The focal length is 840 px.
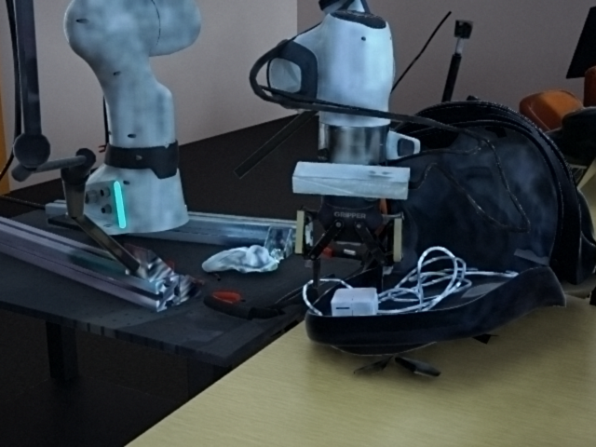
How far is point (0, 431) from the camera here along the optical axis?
159.8 centimetres

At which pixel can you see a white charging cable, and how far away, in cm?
[389, 292], 117.9 cm

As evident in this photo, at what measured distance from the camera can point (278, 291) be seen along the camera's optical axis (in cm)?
128.3

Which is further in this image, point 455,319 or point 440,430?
point 455,319

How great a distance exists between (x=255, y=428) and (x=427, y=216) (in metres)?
0.445

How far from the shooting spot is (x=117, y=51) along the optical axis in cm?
128.9

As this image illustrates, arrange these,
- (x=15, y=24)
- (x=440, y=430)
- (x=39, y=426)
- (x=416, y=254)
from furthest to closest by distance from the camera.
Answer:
(x=39, y=426)
(x=416, y=254)
(x=440, y=430)
(x=15, y=24)

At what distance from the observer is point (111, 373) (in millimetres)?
2704

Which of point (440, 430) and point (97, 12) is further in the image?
point (97, 12)

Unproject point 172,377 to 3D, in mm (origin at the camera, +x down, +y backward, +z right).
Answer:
(490, -2678, -398)

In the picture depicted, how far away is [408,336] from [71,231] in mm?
840

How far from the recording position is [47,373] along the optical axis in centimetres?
270.4

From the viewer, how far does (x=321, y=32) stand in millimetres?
1013

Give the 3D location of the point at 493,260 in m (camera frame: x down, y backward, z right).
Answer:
(0.051, -1.180, 0.273)

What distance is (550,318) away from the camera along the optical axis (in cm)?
120.2

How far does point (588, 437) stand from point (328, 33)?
0.534 meters

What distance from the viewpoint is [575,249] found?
42.97 inches

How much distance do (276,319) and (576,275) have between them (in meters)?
0.404

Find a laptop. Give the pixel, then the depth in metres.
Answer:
[579,173], 2.039 metres
